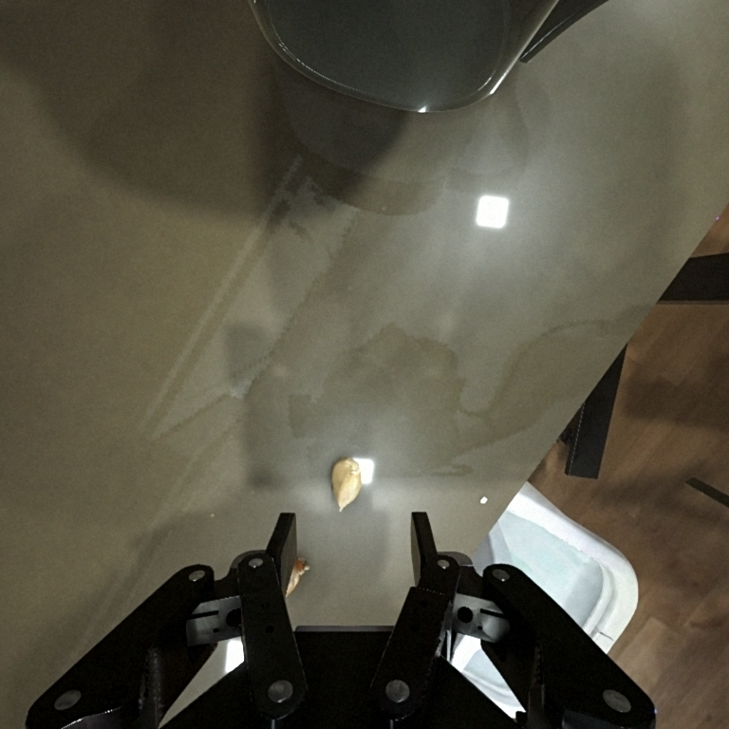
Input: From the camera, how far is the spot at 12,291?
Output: About 24.8cm.
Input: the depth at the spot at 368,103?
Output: About 23.5cm.
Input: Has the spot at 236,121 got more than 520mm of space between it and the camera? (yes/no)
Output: No.
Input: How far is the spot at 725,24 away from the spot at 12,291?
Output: About 41.7cm.
